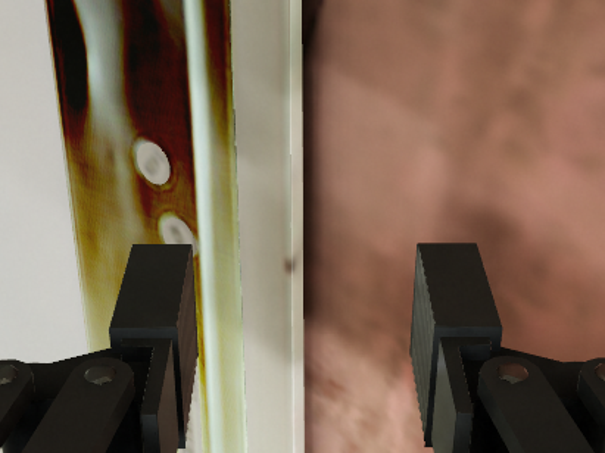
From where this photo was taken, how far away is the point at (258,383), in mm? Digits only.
192

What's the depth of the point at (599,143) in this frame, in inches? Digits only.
5.5

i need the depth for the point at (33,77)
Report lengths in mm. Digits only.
199

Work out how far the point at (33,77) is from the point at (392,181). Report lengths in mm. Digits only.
77

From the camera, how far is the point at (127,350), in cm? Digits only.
11.7

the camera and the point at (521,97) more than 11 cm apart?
yes

